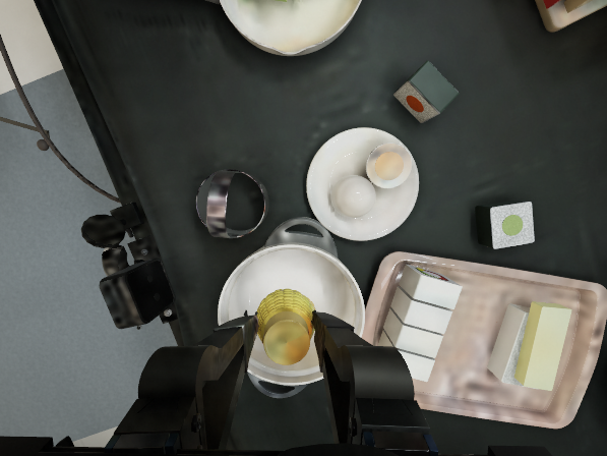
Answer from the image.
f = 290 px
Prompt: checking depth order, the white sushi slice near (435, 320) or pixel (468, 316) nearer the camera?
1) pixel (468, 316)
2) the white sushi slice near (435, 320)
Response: 2)

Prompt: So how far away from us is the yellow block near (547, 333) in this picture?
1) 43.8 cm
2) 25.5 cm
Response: 2)

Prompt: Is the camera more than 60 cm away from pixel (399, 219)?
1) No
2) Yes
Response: 1)

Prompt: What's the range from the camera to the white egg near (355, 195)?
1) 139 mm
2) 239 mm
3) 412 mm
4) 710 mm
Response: 2)

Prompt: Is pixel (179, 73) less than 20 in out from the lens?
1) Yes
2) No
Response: 1)

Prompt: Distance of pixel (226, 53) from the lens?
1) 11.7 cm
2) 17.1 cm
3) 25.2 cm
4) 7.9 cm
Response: 3)

